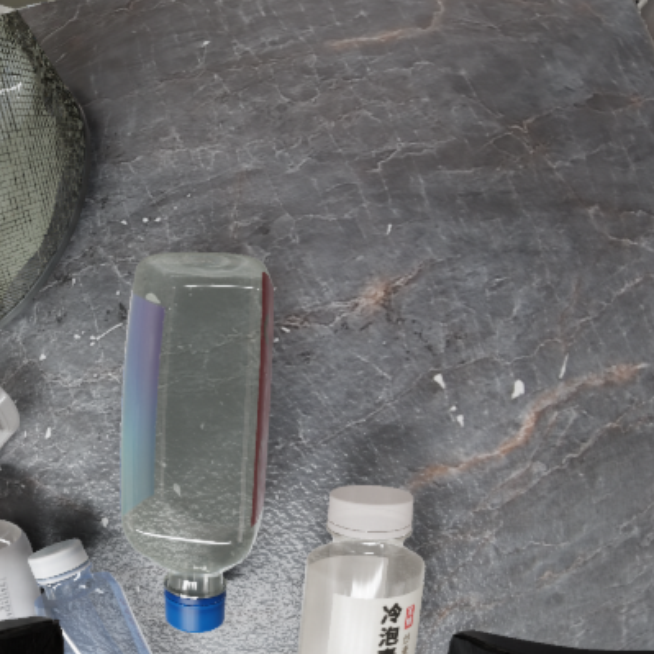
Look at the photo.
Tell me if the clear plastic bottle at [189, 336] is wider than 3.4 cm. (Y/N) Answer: Y
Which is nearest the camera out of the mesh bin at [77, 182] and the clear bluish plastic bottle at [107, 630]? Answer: The clear bluish plastic bottle
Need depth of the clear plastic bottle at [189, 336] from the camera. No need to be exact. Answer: 18 cm
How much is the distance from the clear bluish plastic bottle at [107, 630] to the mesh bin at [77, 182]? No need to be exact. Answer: 25 cm
